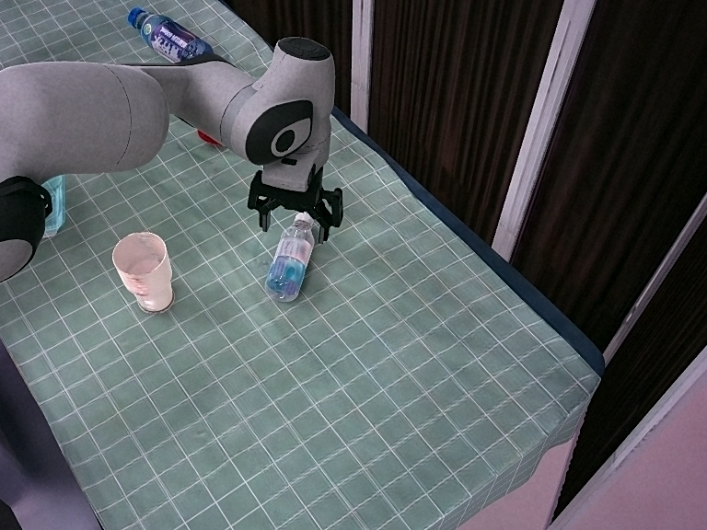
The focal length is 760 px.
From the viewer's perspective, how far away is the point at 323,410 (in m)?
1.127

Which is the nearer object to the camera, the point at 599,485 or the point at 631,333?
the point at 599,485

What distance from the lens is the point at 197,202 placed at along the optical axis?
52.71 inches

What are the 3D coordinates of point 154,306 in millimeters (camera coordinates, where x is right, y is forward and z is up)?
(-313, 1195, -66)

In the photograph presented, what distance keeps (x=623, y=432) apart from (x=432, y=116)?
0.852m

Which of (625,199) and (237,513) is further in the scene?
(625,199)

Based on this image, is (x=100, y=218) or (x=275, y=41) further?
(x=275, y=41)

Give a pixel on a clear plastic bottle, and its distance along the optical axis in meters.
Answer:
(292, 268), 1.202 meters

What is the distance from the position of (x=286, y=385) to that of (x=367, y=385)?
0.401ft

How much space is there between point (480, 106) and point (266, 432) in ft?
2.704

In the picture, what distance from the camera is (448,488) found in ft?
3.501

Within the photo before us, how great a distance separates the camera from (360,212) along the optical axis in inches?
52.55

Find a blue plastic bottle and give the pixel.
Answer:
(176,49)

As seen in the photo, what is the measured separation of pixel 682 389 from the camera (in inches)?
37.74

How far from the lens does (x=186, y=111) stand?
98.2cm

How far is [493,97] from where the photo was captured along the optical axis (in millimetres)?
1504

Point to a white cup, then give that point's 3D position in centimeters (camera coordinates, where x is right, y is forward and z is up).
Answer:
[134,267], at (-34.1, 118.5, -0.4)

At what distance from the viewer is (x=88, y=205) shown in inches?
52.38

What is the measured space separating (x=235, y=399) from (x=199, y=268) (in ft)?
0.811

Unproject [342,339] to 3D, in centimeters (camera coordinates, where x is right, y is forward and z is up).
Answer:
(-1.7, 119.4, -11.7)
